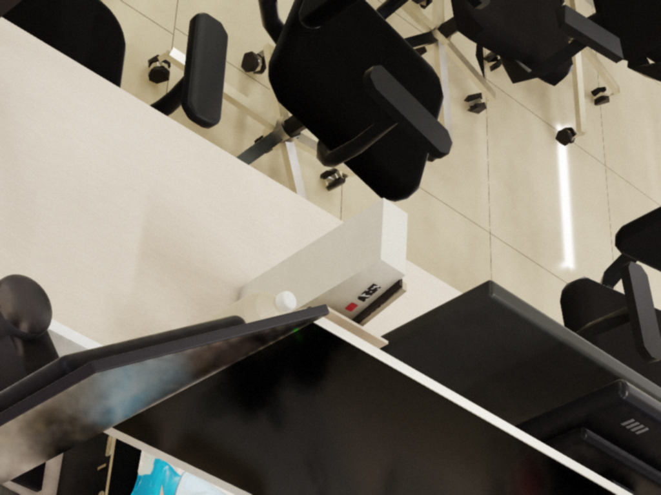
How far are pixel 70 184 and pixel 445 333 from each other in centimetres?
64.3

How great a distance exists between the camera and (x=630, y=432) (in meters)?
2.633

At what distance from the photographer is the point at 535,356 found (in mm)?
2714

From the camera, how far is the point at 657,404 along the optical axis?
2.609 metres

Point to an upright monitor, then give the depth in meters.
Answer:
[55, 414], 1.730 meters

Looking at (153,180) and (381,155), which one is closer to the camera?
(153,180)

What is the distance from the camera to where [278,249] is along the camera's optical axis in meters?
2.904

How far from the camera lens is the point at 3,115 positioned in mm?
2559

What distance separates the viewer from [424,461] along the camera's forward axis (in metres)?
2.128

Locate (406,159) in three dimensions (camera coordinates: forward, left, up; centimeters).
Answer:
(384.7, -17.8, 20.5)

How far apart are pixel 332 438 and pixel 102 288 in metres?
0.611

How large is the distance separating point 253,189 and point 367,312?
0.429 m

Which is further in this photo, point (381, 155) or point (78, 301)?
point (381, 155)

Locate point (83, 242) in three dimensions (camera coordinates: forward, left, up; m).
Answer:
(2.569, 0.383, 0.008)

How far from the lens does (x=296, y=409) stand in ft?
6.687

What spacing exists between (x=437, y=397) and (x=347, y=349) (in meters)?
0.148

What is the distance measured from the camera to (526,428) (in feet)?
8.764

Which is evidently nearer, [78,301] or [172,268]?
[78,301]
